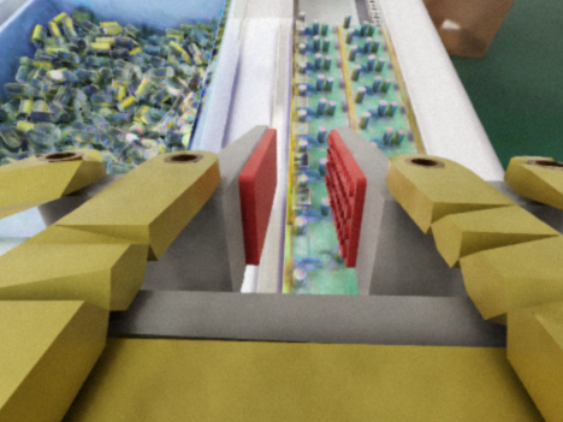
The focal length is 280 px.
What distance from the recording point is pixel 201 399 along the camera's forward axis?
0.016 metres

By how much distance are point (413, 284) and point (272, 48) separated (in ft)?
0.881

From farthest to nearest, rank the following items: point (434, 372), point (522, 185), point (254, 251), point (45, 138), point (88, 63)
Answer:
point (88, 63)
point (45, 138)
point (254, 251)
point (522, 185)
point (434, 372)

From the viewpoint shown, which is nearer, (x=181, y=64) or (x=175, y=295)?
(x=175, y=295)

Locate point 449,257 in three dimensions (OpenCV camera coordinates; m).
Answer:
(0.016, 0.005, 0.026)

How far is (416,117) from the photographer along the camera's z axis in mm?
211

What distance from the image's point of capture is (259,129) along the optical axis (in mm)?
98

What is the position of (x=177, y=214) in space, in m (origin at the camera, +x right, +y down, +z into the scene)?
(-0.011, 0.000, 0.032)

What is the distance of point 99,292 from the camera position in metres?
0.020

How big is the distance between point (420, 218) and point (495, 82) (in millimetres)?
1906

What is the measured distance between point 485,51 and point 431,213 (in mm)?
2059

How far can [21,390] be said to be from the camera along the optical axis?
13mm

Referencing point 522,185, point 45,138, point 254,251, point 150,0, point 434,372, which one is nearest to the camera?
point 434,372

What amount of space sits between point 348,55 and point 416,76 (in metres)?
0.066

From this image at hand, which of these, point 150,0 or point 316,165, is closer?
point 316,165

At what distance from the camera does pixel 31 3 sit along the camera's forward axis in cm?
21.7

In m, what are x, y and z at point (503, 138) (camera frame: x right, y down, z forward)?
(0.991, -0.318, 1.215)

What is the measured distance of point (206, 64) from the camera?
21.9 cm

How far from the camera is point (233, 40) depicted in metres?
0.235

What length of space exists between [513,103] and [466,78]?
10.44 inches

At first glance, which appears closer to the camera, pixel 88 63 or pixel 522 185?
pixel 522 185

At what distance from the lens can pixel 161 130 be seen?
0.549 feet
